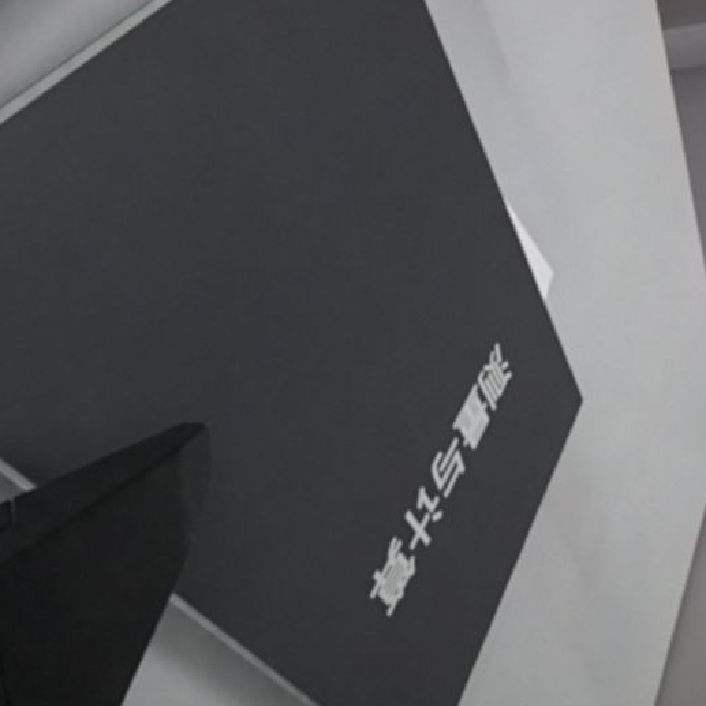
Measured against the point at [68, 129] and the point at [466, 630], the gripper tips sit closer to the point at [68, 129].
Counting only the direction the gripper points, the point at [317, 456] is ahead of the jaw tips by 2.9 inches.
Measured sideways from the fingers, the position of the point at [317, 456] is 1.5 inches to the left.
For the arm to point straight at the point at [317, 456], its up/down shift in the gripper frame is 1.6 inches down.
